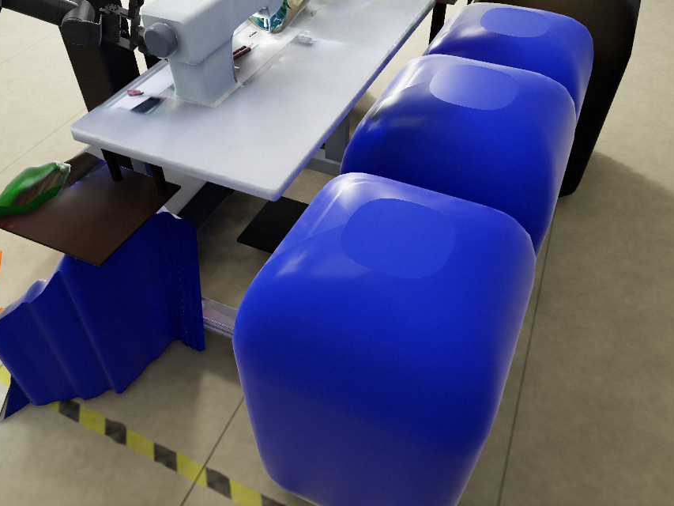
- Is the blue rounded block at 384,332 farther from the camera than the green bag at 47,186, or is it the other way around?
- The green bag
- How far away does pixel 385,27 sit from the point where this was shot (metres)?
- 1.80 metres
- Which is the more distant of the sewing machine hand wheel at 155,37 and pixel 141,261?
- Pixel 141,261
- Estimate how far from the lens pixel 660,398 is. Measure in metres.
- 1.78 metres
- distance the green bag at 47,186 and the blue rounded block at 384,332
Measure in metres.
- 1.00 metres
